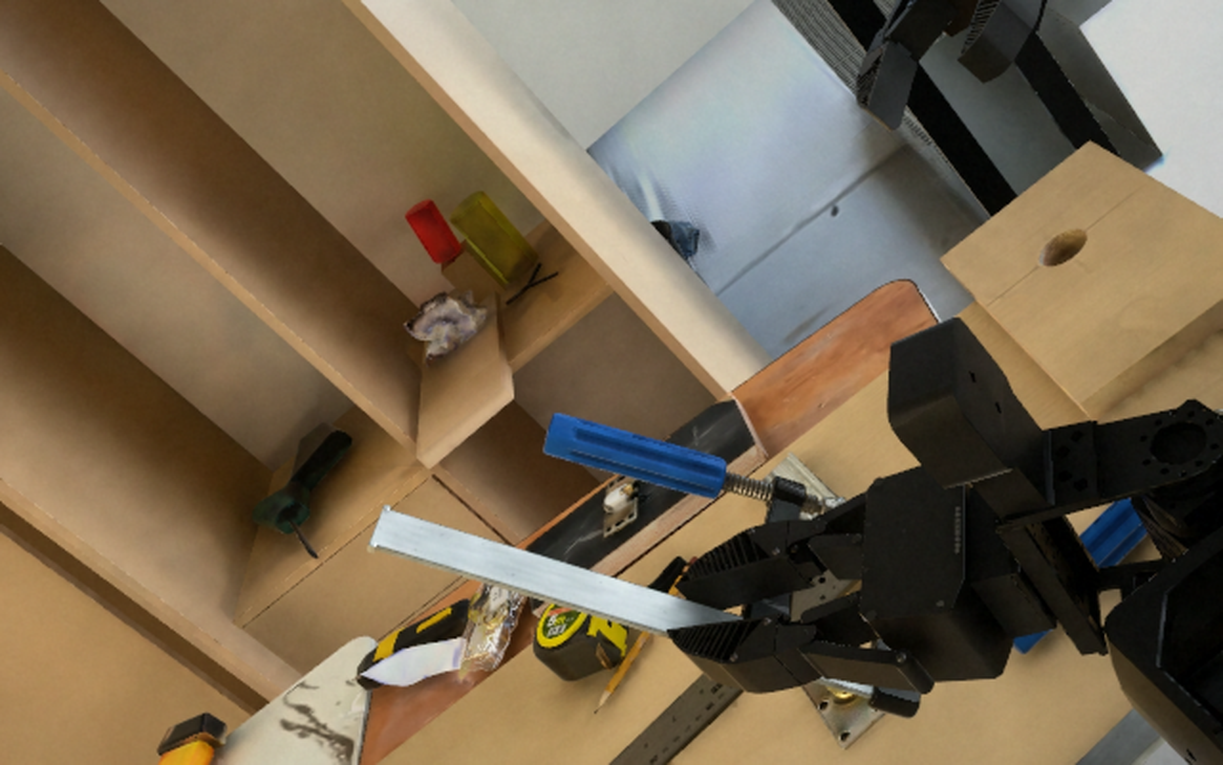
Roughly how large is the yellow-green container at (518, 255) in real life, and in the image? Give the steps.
Real size ≈ 15.0 cm
Edges: (462, 201), (525, 273)
Apparent size = √((525 - 462)² + (273 - 201)²) = 96 px
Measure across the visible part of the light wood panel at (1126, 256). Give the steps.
Real size ≈ 14.1 cm
Edges: (1018, 342), (1195, 202)
Apparent size = √((1195 - 1018)² + (342 - 202)²) = 226 px
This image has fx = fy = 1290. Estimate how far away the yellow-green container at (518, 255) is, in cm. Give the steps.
Distance = focal length × real size / apparent size = 1290 × 15.0 / 96 = 201.6 cm
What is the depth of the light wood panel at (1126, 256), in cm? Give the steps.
Distance = focal length × real size / apparent size = 1290 × 14.1 / 226 = 80.5 cm
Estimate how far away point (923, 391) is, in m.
0.463
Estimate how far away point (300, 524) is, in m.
2.056
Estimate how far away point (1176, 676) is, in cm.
48.9
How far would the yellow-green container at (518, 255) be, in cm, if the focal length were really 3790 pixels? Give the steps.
Distance = focal length × real size / apparent size = 3790 × 15.0 / 96 = 592.2 cm
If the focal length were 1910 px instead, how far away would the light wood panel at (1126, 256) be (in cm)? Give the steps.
Distance = focal length × real size / apparent size = 1910 × 14.1 / 226 = 119.2 cm
